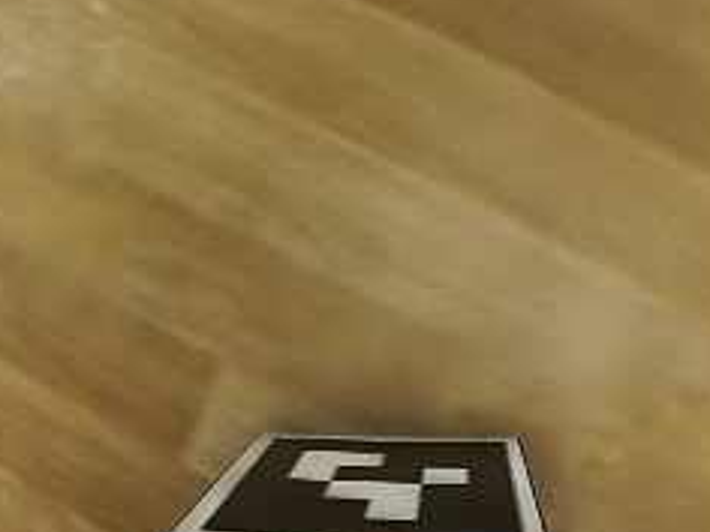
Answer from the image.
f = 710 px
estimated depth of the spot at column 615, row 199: 5.4 in
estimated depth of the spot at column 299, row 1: 5.7 in
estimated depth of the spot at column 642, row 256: 5.4 in
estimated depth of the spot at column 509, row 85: 5.5 in
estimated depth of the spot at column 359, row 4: 5.6 in
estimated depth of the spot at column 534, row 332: 5.6 in
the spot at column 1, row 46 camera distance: 6.1 in
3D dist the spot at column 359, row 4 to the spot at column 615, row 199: 2.6 in
